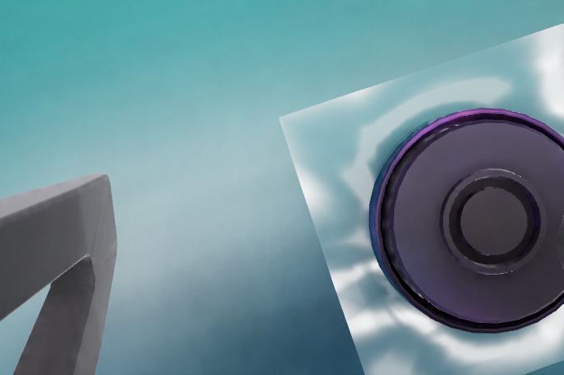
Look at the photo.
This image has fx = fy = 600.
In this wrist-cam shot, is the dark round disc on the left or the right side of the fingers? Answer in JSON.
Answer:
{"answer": "right"}
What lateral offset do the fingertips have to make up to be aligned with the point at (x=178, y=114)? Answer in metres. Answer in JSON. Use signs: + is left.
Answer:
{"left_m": 0.035}
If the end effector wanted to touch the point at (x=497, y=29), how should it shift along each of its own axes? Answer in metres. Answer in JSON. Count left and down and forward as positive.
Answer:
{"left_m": -0.058, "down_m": -0.005, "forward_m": 0.093}
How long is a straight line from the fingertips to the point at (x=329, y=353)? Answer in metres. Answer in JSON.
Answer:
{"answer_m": 0.091}
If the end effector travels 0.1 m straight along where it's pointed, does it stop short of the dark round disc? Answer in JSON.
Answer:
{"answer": false}
